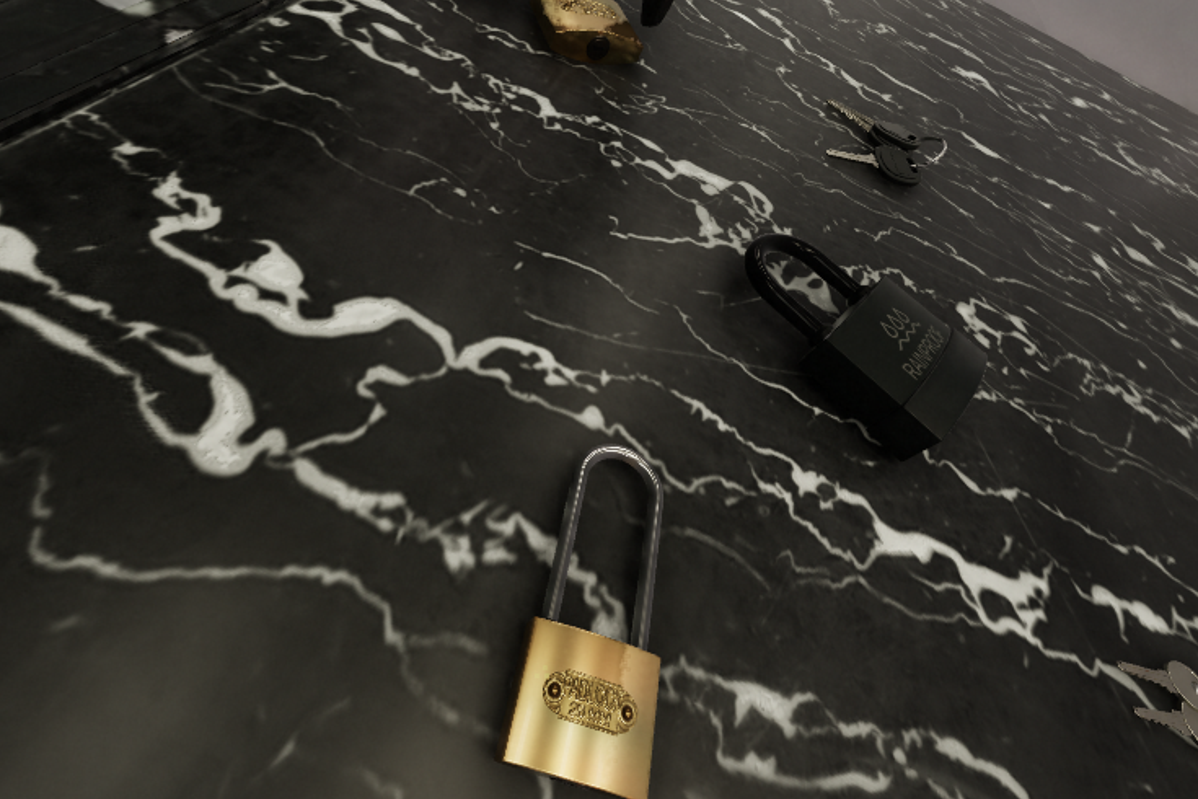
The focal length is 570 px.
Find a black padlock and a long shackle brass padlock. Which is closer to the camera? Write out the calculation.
Black padlock: pixel (880, 380), depth ≈ 18.0 cm
Long shackle brass padlock: pixel (600, 710), depth ≈ 11.1 cm
Compare the depths: 11.1 < 18.0
Answer: long shackle brass padlock
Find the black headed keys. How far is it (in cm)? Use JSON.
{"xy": [889, 163], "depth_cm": 30.1}
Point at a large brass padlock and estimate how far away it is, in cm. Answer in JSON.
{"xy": [563, 22], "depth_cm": 26.3}
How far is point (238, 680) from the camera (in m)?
0.107
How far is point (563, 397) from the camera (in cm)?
16.4
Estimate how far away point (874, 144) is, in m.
0.315
